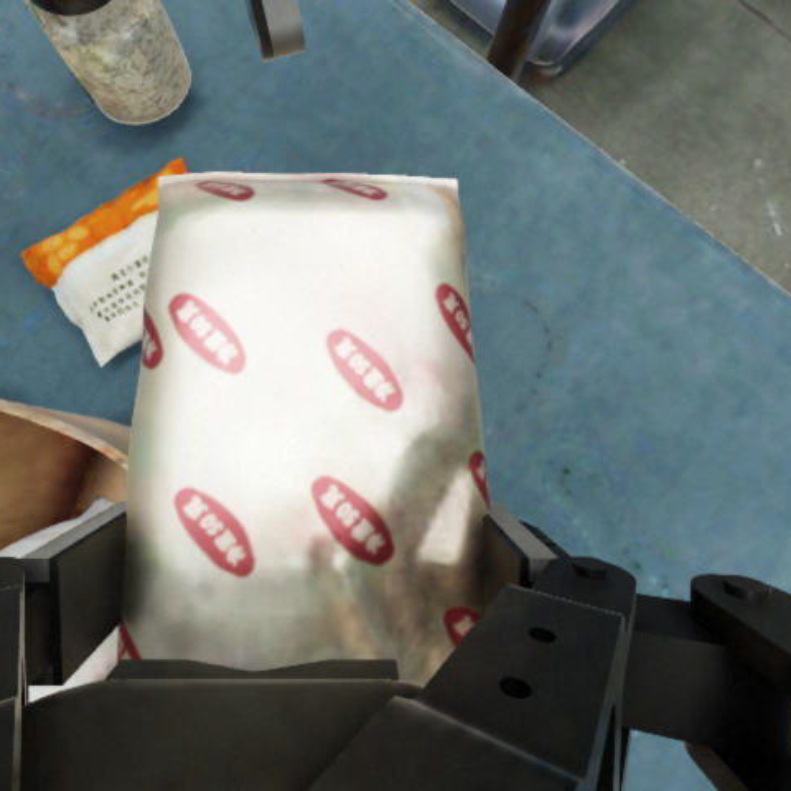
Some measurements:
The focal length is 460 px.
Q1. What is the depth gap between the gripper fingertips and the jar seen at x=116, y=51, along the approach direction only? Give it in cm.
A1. The jar seen at x=116, y=51 is 17.4 cm ahead.

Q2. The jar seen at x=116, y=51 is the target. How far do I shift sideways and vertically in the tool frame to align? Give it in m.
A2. Go 0.132 m left and 0.232 m up.

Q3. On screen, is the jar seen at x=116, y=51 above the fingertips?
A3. Yes.

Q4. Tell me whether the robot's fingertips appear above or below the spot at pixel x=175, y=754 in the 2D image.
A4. The robot's fingertips appear above the spot at pixel x=175, y=754 in the 2D image.

